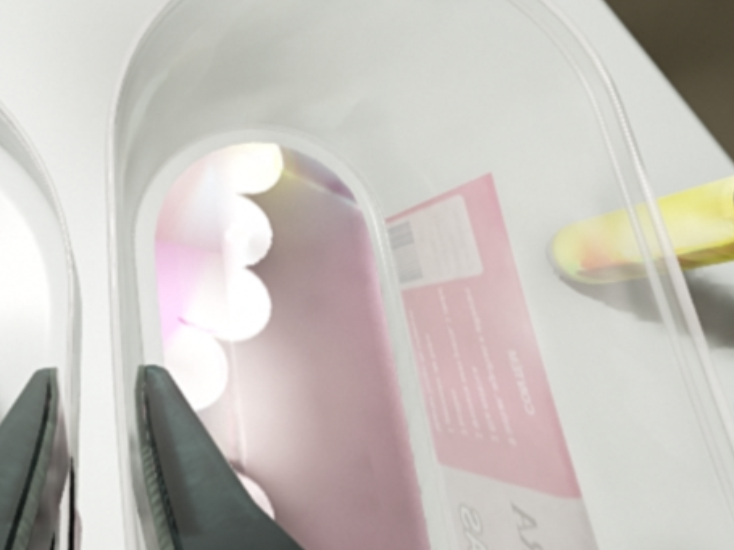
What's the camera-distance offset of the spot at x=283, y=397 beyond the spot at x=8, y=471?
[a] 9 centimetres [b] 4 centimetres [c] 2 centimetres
a
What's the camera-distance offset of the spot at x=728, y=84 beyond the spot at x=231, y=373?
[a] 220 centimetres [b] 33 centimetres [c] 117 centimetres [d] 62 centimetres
c
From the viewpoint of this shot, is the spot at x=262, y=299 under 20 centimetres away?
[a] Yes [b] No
a
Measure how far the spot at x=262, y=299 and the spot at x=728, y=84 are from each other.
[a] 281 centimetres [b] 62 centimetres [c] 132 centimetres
c
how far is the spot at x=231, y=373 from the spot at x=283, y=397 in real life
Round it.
1 centimetre
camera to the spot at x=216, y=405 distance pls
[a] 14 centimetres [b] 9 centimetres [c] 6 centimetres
a
